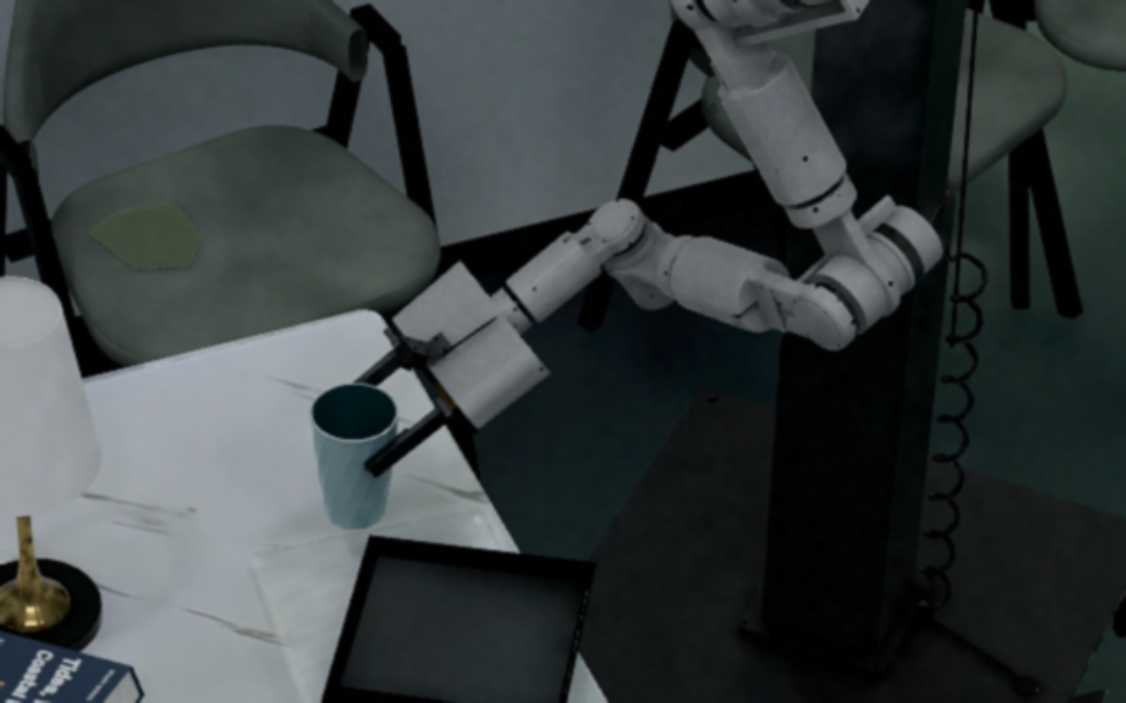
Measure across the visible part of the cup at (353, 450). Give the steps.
Physical span ≈ 14.3 cm
Edges: (353, 383), (353, 529)
Span in the image = 529 - 383 = 146 px
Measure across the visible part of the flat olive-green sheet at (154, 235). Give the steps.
Physical span ≈ 12.4 cm
Edges: (95, 238), (200, 233)
Span in the image = sqrt((200 - 95)^2 + (238 - 233)^2) = 105 px
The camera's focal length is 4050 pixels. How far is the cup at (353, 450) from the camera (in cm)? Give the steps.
Depth = focal length * physical span / span in the image = 4050 * 14.3 / 146 = 396.7 cm
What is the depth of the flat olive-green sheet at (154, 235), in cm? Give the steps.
Depth = focal length * physical span / span in the image = 4050 * 12.4 / 105 = 478.3 cm
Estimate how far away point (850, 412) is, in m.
4.282
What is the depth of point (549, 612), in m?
3.895
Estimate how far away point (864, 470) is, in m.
4.324
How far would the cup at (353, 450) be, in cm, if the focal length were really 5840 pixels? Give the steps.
Depth = focal length * physical span / span in the image = 5840 * 14.3 / 146 = 572.0 cm
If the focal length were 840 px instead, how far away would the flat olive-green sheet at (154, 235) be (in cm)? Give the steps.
Depth = focal length * physical span / span in the image = 840 * 12.4 / 105 = 99.2 cm
